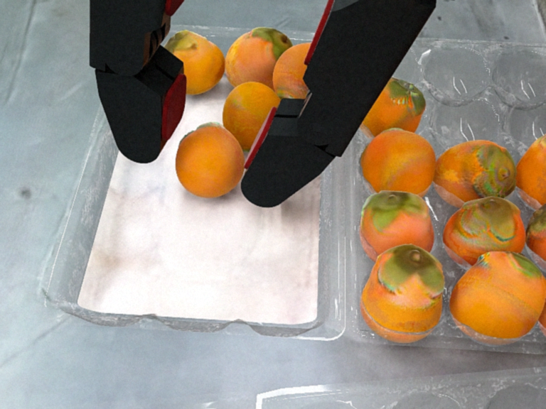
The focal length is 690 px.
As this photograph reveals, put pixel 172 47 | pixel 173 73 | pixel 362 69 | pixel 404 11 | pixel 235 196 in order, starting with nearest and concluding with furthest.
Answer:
1. pixel 404 11
2. pixel 362 69
3. pixel 173 73
4. pixel 235 196
5. pixel 172 47

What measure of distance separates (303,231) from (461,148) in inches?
4.02

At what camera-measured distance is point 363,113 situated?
0.33 meters

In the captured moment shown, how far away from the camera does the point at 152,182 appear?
1.393 ft

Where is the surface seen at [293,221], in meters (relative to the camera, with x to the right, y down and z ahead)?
(0.012, 0.010, 0.407)

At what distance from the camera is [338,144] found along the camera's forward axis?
344 millimetres

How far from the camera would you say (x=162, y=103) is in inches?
13.97

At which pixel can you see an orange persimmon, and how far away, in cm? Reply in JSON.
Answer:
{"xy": [215, 147], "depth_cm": 39.0}

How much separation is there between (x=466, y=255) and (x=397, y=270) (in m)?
0.06

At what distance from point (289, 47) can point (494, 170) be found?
15.6 centimetres

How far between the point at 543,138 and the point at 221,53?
0.686ft

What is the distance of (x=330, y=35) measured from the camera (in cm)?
31.0

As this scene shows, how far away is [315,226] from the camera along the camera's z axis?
0.40 meters

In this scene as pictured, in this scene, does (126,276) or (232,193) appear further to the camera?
(232,193)

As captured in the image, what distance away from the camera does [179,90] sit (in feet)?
1.22

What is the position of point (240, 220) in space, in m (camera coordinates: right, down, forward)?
(-0.019, 0.009, 0.407)

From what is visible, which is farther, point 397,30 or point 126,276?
point 126,276

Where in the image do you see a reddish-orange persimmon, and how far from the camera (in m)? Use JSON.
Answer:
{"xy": [477, 222], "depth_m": 0.362}

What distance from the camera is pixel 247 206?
41.4 centimetres
